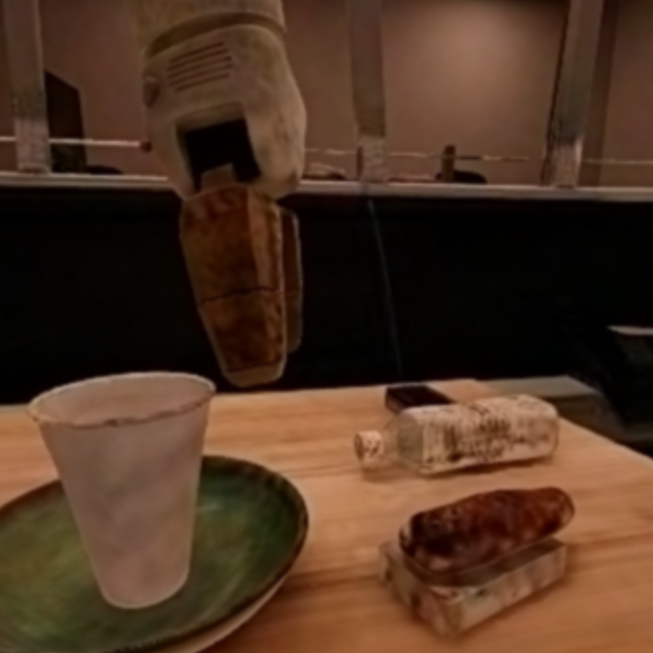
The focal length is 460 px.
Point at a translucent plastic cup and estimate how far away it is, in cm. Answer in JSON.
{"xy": [123, 472], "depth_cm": 23.7}
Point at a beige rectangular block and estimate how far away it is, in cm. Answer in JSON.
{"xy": [432, 601], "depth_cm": 26.1}
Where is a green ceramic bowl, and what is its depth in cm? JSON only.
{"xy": [45, 601], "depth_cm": 27.7}
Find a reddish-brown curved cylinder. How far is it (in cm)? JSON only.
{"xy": [492, 518], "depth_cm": 27.4}
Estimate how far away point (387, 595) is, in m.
0.291
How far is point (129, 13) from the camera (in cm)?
23.3
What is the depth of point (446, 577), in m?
0.271
